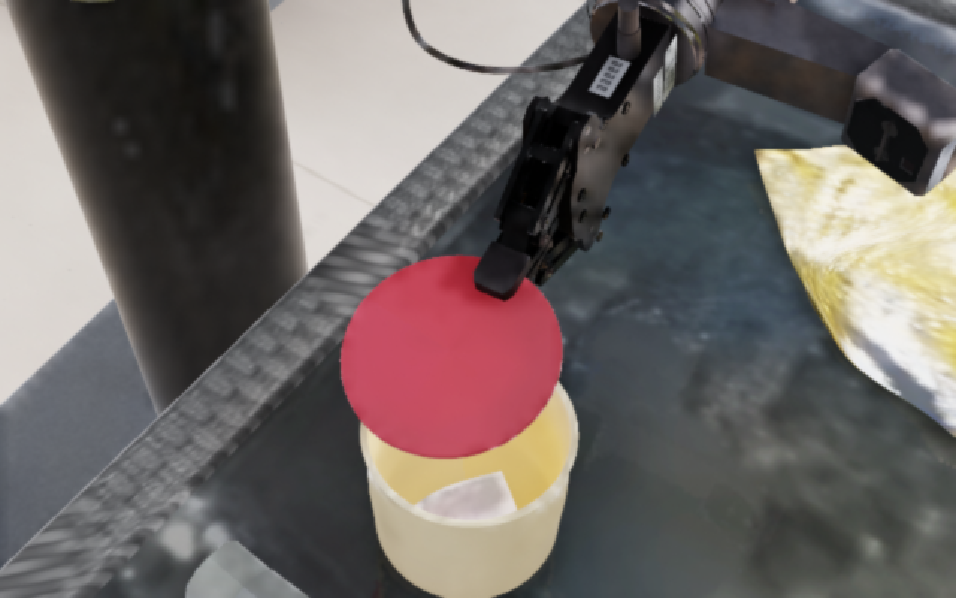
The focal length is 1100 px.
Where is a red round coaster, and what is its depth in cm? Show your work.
Pixel: (427, 368)
Endpoints: (340, 357), (563, 357)
Size in pixels = 563 − 340 = 223 px
Actual size ≈ 8.9 cm
Depth = focal length × actual size ÷ size in pixels = 1100 × 8.9 ÷ 223 = 43.9 cm
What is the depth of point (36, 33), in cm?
52.8
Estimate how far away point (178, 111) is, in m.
0.558
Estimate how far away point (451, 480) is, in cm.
53.9
